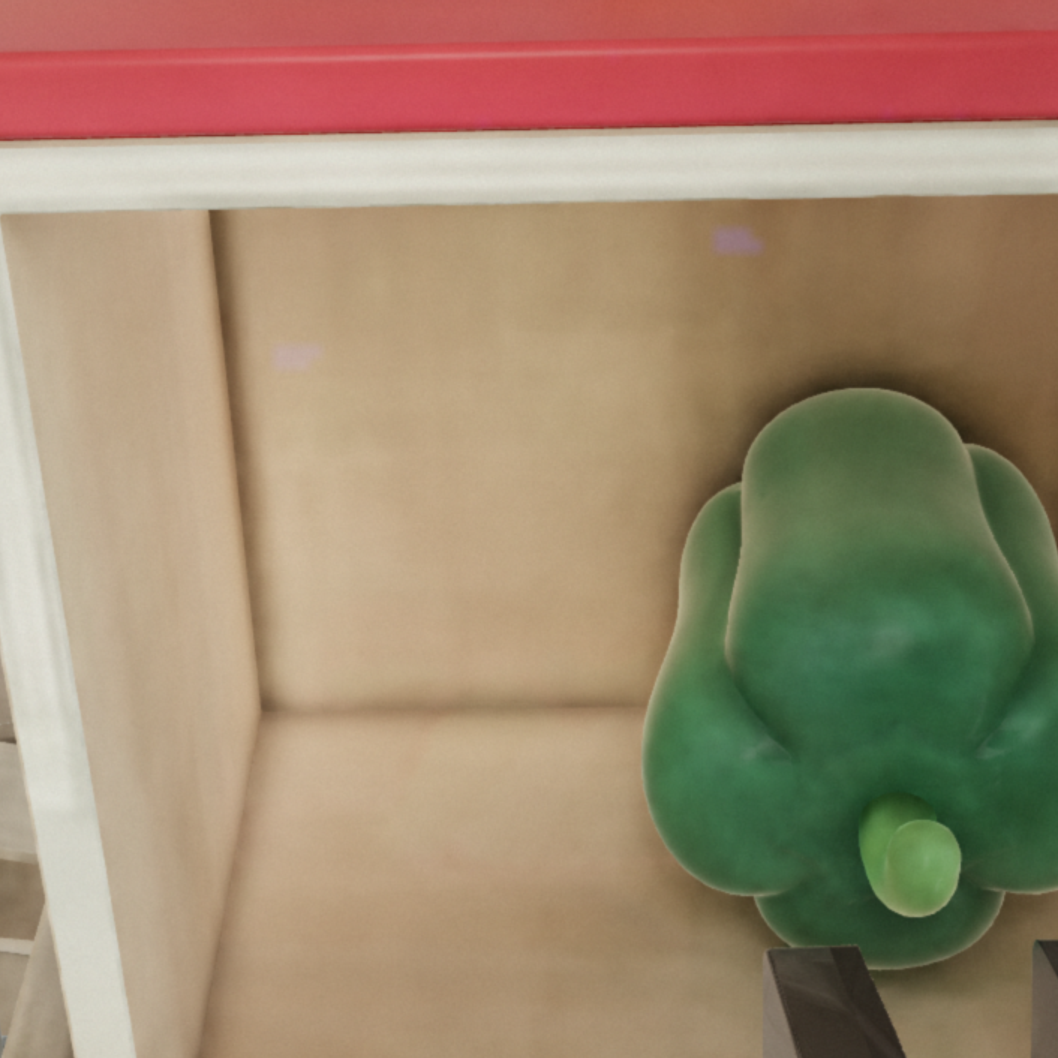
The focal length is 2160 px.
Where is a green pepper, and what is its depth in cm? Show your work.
Position in the image: (886, 768)
Endpoints: (748, 451), (976, 940)
Size in pixels = √((976 − 748)² + (940 − 451)²) = 540 px
True size ≈ 5.8 cm
Distance = focal length × true size / size in pixels = 2160 × 5.8 / 540 = 23.2 cm
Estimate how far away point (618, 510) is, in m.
0.262
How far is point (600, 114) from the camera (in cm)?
14.6
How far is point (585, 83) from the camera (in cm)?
14.5
